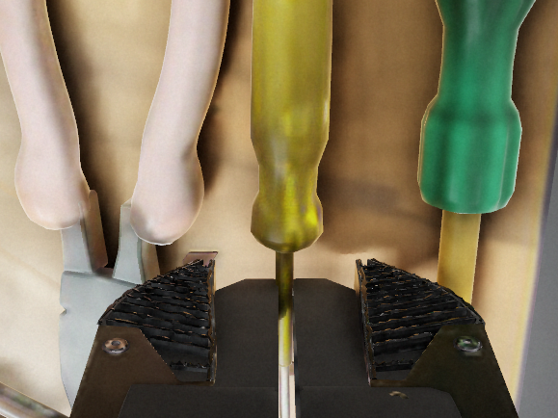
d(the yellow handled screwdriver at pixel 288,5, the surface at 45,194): 8.5 cm.
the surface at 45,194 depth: 19.7 cm.
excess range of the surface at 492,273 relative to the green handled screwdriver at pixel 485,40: 3.9 cm.
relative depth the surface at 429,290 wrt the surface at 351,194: -3.2 cm.
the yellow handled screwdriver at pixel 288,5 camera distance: 15.9 cm.
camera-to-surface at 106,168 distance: 21.2 cm.
